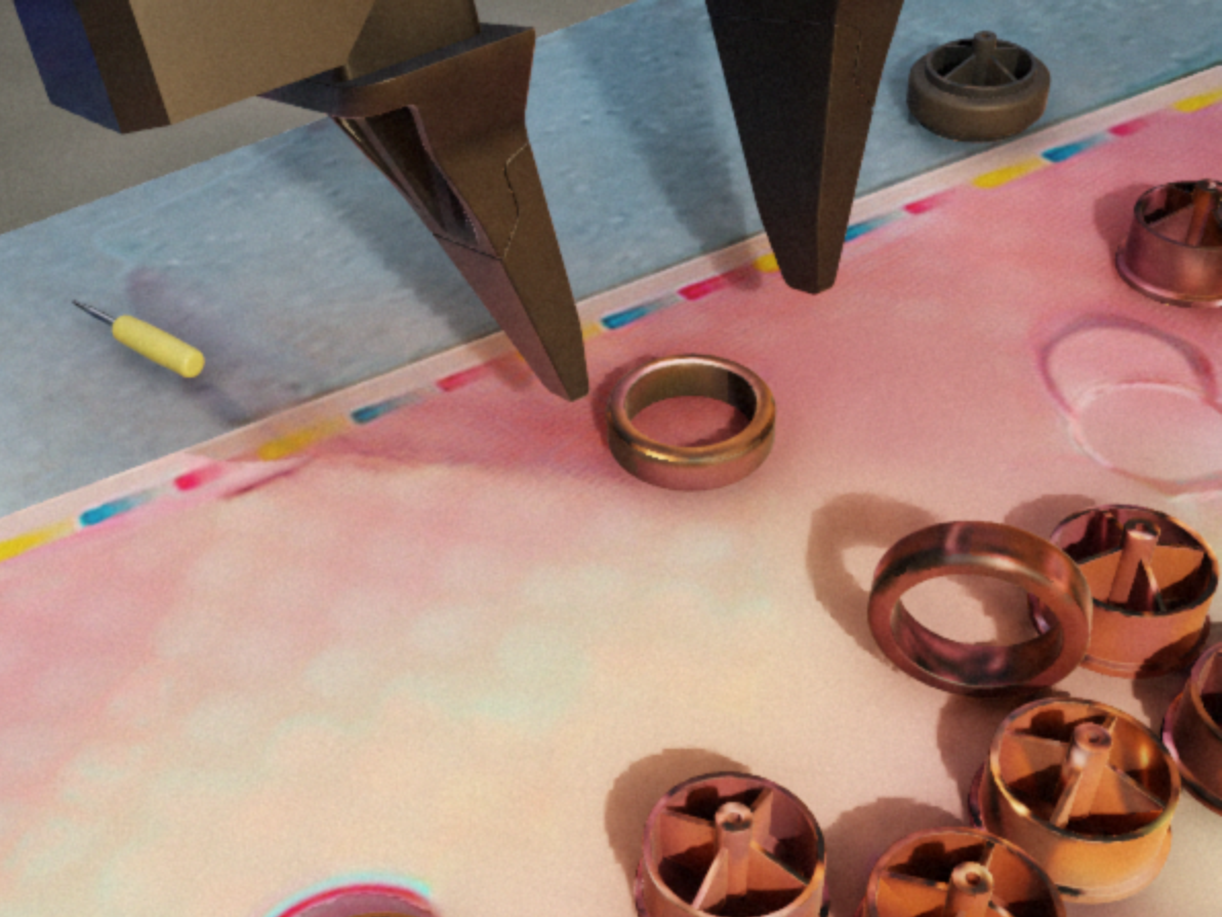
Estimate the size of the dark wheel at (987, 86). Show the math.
Physical size: about 3.3 cm
Opposite edges: (912, 113), (1045, 66)
Size in pixels = sqrt((1045 - 912)^2 + (113 - 66)^2) = 141 px
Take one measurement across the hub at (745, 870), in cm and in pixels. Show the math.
Physical size: about 2.6 cm
Opposite edges: (640, 857), (826, 881)
Size in pixels = sqrt((826 - 640)^2 + (881 - 857)^2) = 188 px
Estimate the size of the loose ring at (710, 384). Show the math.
Physical size: about 3.2 cm
Opposite edges: (606, 422), (774, 422)
Size in pixels = 774 - 606 = 168 px
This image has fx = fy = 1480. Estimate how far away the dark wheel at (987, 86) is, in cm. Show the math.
Depth = focal length * physical size / size in pixels = 1480 * 3.3 / 141 = 34.6 cm
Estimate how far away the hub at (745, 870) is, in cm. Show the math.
Depth = focal length * physical size / size in pixels = 1480 * 2.6 / 188 = 20.5 cm
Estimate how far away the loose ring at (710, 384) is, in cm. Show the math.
Depth = focal length * physical size / size in pixels = 1480 * 3.2 / 168 = 28.2 cm
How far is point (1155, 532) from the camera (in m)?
0.236
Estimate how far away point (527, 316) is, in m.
0.252
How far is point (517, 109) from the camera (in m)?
0.228
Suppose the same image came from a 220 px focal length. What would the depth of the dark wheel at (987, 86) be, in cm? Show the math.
Depth = focal length * physical size / size in pixels = 220 * 3.3 / 141 = 5.1 cm
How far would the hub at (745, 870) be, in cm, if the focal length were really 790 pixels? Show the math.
Depth = focal length * physical size / size in pixels = 790 * 2.6 / 188 = 10.9 cm
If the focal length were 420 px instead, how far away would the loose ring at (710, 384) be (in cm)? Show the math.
Depth = focal length * physical size / size in pixels = 420 * 3.2 / 168 = 8.0 cm
